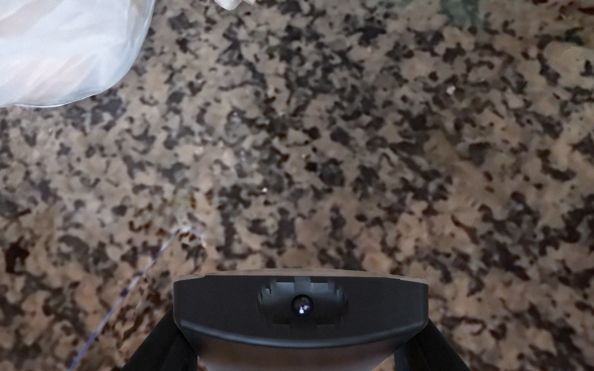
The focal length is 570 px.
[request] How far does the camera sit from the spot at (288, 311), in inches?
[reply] 4.1 in
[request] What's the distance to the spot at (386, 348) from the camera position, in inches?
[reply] 4.6 in
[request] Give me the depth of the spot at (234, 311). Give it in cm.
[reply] 10.2 cm
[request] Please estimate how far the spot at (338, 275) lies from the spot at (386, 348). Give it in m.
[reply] 0.023 m
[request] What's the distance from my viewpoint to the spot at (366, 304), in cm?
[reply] 10.4 cm
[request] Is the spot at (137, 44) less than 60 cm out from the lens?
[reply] yep
